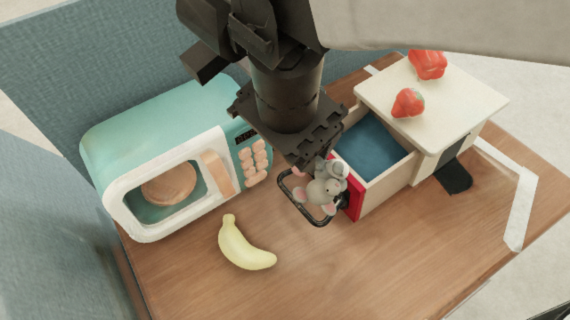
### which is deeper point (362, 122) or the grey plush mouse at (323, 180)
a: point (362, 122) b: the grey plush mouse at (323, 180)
a

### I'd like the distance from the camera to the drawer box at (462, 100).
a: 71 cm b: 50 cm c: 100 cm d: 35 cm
b

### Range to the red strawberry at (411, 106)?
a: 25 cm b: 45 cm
b

